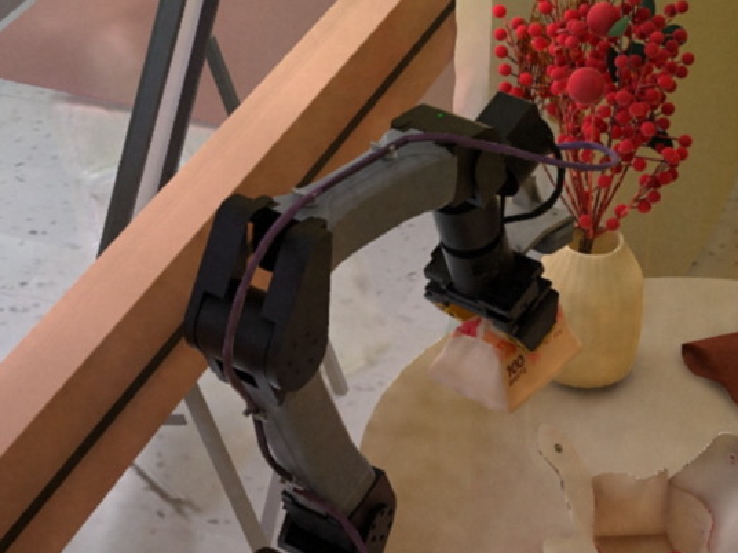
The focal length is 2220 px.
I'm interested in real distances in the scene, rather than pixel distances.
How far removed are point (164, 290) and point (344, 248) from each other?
24.9cm

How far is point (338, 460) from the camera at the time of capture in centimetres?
179.3

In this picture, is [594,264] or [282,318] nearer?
[282,318]

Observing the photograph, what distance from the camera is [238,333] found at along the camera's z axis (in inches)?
64.59

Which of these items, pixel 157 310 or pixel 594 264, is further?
pixel 594 264

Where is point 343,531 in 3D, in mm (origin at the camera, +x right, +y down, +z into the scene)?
(-21, 210, 1823)

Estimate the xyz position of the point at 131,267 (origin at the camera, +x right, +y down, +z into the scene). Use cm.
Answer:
(-19.9, -0.8, 186.4)

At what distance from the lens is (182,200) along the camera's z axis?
6.415 ft

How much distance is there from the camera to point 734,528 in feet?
6.28

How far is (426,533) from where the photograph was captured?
80.43 inches

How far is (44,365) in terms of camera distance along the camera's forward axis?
5.726ft

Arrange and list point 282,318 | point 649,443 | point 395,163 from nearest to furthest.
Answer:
1. point 282,318
2. point 395,163
3. point 649,443

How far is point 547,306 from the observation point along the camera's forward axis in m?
1.93

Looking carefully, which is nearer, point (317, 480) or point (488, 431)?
point (317, 480)

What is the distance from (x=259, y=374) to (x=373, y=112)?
0.69 meters

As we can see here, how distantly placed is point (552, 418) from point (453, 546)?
0.22 metres

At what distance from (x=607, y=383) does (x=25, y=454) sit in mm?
739

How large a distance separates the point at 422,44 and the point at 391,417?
43.7 centimetres

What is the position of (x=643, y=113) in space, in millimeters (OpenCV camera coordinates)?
(261, -155, 2102)

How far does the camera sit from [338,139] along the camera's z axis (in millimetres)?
2198

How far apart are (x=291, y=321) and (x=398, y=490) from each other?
512 mm

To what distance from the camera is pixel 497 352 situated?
1954mm

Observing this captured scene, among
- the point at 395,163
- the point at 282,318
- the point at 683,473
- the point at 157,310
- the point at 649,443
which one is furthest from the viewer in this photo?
the point at 649,443
